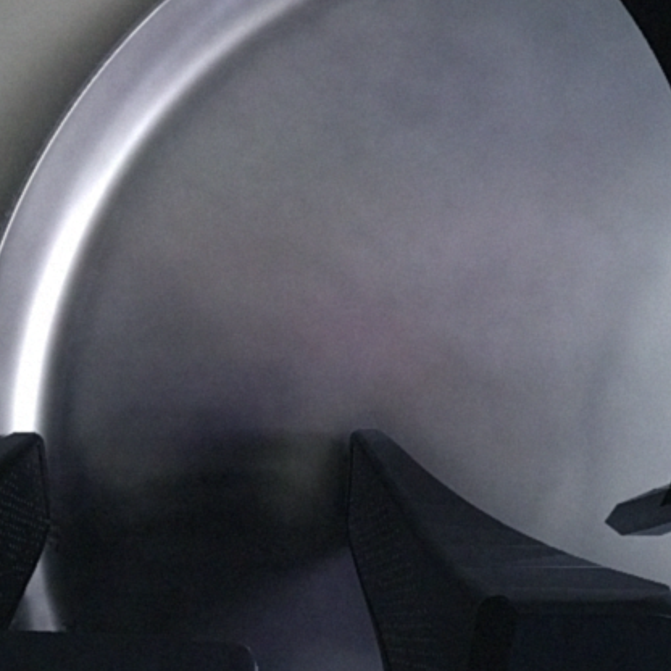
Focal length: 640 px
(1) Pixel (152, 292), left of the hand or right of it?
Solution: left
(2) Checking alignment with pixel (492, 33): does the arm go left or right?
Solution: right
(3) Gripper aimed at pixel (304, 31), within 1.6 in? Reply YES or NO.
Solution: NO
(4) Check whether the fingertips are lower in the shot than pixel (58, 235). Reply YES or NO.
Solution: YES
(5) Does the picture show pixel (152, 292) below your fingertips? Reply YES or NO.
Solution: NO
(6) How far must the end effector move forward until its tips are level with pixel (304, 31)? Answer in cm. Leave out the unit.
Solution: 4.9
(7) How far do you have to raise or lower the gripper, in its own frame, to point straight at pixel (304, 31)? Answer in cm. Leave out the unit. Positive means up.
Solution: 8.7
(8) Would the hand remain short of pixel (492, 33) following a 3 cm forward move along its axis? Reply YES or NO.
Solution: YES
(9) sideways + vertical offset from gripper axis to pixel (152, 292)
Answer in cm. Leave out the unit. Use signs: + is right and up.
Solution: -1.1, 3.2
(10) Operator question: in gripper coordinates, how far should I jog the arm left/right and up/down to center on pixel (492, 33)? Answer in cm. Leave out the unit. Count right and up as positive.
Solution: 6.7, 8.6
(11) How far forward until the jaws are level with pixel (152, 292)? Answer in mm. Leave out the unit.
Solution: 21
